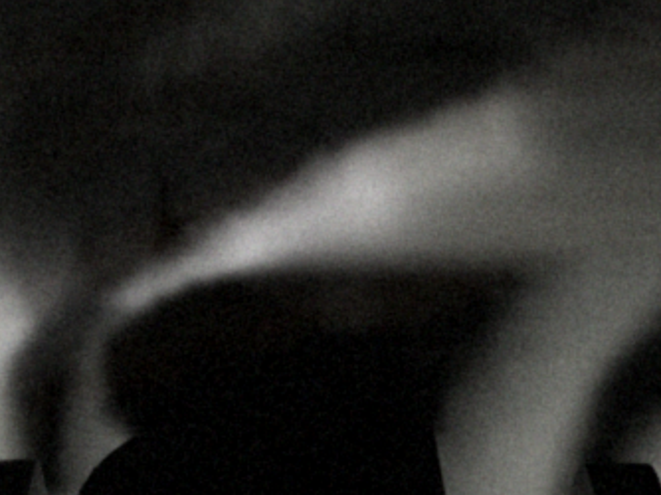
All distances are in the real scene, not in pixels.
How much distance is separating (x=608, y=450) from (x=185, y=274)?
0.165 feet

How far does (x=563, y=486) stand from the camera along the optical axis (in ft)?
0.351

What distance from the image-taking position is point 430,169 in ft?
0.268

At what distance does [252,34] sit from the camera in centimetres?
7.4

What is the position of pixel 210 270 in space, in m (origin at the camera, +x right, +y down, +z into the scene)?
(-0.011, 0.002, 0.087)

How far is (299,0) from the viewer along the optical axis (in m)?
0.072

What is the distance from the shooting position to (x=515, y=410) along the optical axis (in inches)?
3.92

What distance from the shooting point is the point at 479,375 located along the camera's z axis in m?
0.096

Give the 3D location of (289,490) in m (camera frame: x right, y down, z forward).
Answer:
(-0.004, 0.023, 0.090)

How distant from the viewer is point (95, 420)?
3.84 inches

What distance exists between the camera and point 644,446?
10.4cm

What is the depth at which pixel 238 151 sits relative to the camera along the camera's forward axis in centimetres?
8.0

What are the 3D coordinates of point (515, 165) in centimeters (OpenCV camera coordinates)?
(1.5, -0.7, 8.2)
